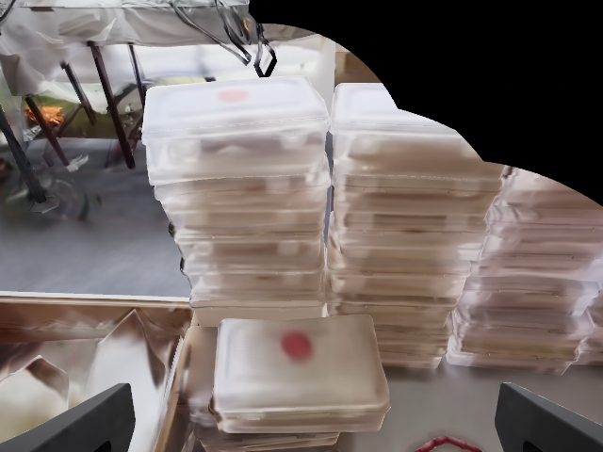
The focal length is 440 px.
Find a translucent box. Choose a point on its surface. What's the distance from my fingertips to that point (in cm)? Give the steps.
Where the fingertips would meet: pixel (315, 402), depth ≈ 11.9 cm
Translucent box: pixel (319, 391), depth ≈ 26.6 cm
Forward = object depth − fingertip depth = 26.6 − 11.9 = 14.7 cm
Right of the fingertips ≈ 0.7 cm
Down from the fingertips ≈ 5.2 cm
Total distance = √(forward² + right² + down²) = √(14.7² + 0.7² + 5.2²) = 15.6 cm
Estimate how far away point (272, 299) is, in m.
0.332
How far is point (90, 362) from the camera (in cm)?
35.5
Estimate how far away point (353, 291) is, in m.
0.329
